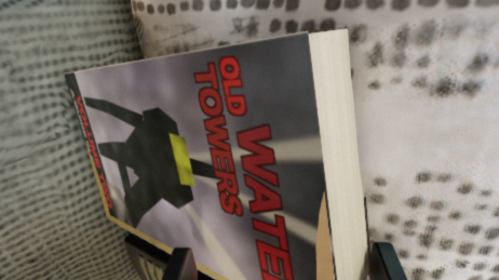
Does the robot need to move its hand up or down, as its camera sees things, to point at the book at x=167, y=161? Up, toward the book.
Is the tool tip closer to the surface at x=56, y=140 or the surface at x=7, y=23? The surface at x=56, y=140 is nearest.
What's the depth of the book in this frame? The book sits about 4.8 inches away.
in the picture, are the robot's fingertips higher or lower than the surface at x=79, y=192 The robot's fingertips are lower in the picture.
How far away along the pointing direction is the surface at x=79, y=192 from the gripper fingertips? 1.9 inches from the fingertips.
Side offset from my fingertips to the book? Maybe 2.1 inches left.
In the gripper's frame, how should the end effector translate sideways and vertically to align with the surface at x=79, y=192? Shift 5.2 inches left and 0.6 inches down.
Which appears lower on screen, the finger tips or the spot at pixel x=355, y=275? The spot at pixel x=355, y=275 is lower in the picture.
